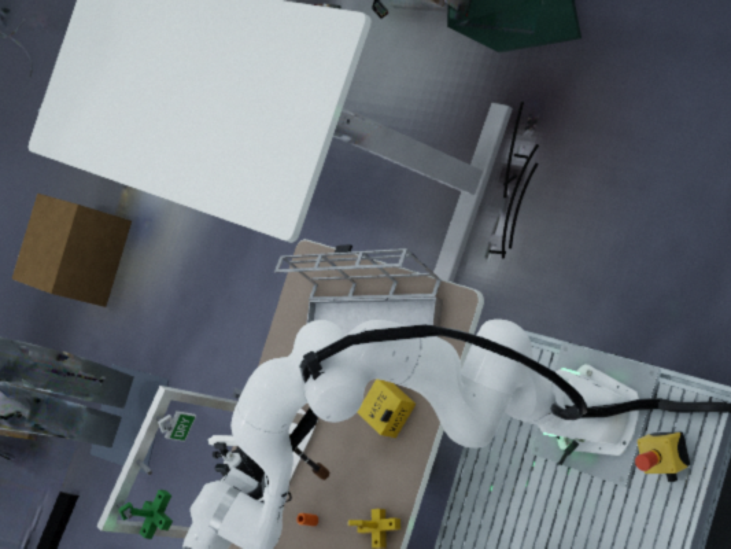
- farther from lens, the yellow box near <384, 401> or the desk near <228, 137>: the desk
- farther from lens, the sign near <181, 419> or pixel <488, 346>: the sign near <181, 419>
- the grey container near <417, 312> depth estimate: 296cm
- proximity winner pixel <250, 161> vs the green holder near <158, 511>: the green holder near <158, 511>
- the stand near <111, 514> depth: 280cm
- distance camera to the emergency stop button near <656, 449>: 259cm
